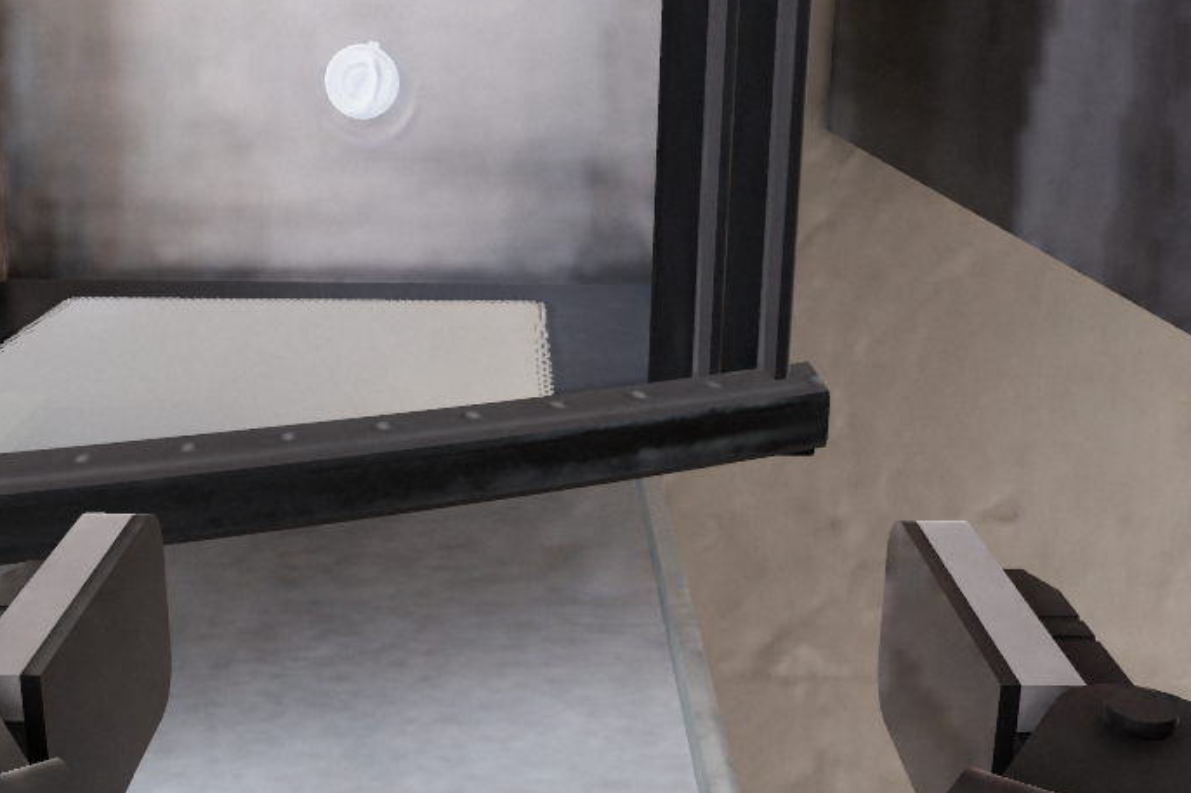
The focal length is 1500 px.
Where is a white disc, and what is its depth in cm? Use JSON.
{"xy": [358, 80], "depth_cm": 61.0}
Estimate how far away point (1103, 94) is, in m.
0.67
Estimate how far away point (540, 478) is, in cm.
40.6
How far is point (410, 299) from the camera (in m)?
0.61
